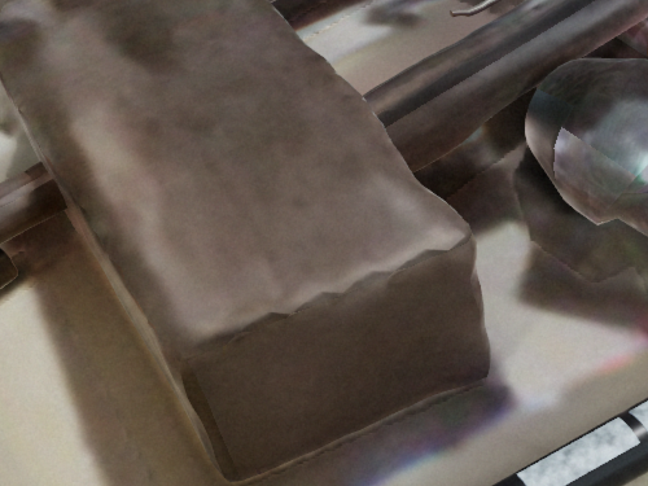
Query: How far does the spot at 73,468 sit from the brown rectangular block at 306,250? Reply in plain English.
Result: The vector from the brown rectangular block at 306,250 to the spot at 73,468 has a length of 9.4 cm.
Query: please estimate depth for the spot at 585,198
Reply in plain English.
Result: The spot at 585,198 is at a depth of 29.7 cm.
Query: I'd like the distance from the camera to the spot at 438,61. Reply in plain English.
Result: As far as I can tell, the spot at 438,61 is 31.9 cm from the camera.
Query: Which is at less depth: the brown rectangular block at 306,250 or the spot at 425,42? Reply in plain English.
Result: Comparing the brown rectangular block at 306,250 and the spot at 425,42, the smaller distance from the camera belongs to the brown rectangular block at 306,250.
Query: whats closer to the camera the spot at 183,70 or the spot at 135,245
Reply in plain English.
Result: The spot at 183,70 and the spot at 135,245 differ in depth, and the closer of them is the spot at 135,245.
